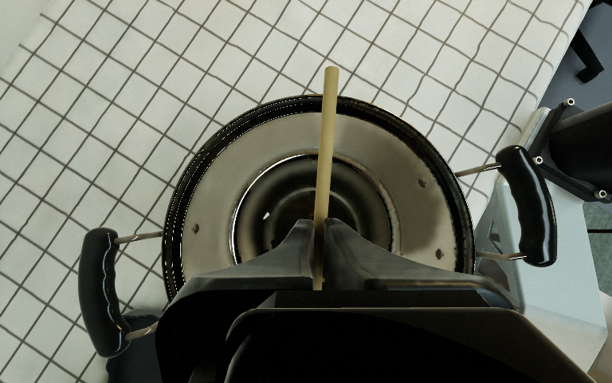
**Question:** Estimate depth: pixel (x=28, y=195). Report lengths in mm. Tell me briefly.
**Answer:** From the viewpoint of this photo, pixel (x=28, y=195) is 326 millimetres away.

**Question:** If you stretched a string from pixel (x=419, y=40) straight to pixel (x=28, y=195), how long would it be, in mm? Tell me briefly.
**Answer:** The estimated distance from pixel (x=28, y=195) to pixel (x=419, y=40) is 517 millimetres.

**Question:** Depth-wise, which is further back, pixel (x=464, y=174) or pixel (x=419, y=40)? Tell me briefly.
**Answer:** Of pixel (x=464, y=174) and pixel (x=419, y=40), the one farther from the camera is pixel (x=419, y=40).

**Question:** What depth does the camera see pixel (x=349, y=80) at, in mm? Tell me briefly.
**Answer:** Along the camera's viewing axis, pixel (x=349, y=80) is 339 millimetres out.

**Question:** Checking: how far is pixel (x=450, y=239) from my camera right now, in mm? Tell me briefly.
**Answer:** Along the camera's viewing axis, pixel (x=450, y=239) is 208 millimetres out.

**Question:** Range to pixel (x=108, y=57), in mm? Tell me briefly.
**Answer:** Pixel (x=108, y=57) lies at roughly 342 millimetres from the camera.

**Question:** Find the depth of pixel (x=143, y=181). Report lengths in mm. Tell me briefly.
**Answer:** Pixel (x=143, y=181) is at a depth of 327 millimetres.

